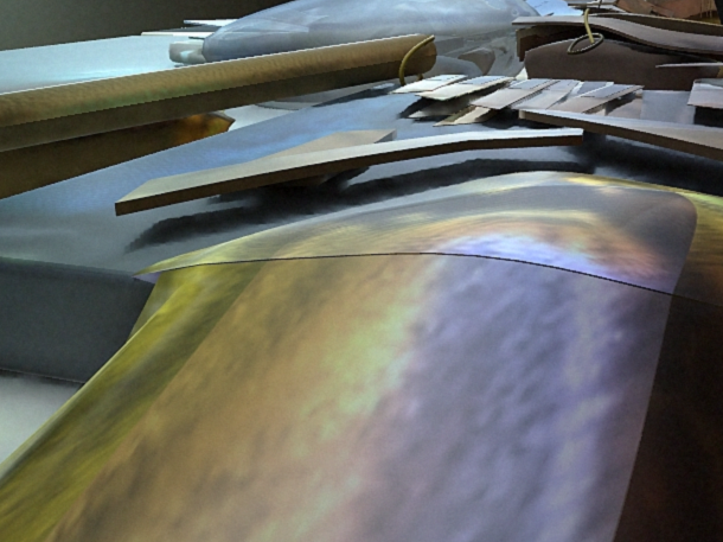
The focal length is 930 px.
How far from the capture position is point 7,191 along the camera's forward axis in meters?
0.35

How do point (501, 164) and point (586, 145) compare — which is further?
point (586, 145)

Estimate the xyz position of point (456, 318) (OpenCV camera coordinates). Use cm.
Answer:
(1.4, 0.7, 13.9)

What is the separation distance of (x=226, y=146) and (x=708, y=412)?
0.24 meters

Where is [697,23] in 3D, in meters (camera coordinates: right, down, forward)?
(0.196, -0.145, 0.541)

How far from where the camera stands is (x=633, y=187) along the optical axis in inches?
8.35

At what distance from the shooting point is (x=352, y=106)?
1.408ft

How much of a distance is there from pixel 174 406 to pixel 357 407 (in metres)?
0.03

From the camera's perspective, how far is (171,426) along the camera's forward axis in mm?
126

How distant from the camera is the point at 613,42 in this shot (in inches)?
21.36

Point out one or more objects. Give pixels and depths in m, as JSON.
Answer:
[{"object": "long tan rod", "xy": [140, 106], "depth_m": 0.353}]

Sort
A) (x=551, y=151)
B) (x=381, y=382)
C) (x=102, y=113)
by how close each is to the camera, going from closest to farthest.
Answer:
(x=381, y=382)
(x=551, y=151)
(x=102, y=113)

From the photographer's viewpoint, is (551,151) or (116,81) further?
(116,81)

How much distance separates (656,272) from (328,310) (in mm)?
54

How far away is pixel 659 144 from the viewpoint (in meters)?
0.25

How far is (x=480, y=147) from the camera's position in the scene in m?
0.27

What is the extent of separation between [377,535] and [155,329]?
6.6 centimetres

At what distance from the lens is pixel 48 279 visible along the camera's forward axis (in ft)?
0.63
